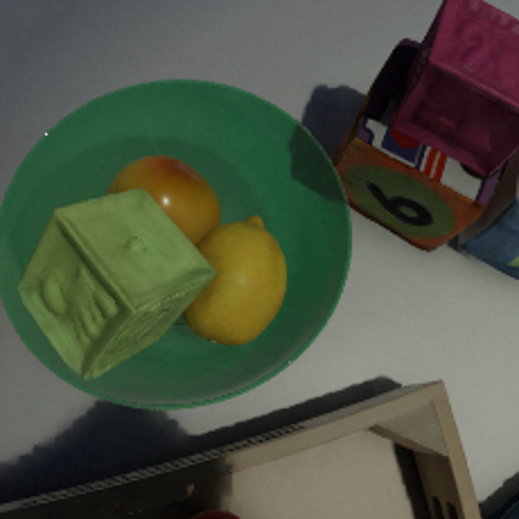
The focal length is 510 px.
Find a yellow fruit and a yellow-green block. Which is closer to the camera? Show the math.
Yellow fruit: pixel (247, 251), depth ≈ 22.9 cm
Yellow-green block: pixel (111, 305), depth ≈ 18.5 cm
Depths: 18.5 < 22.9
Answer: yellow-green block
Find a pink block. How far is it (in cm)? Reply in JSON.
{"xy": [459, 107], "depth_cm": 18.4}
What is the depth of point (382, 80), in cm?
22.5
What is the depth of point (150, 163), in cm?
23.2
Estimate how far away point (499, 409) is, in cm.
26.9
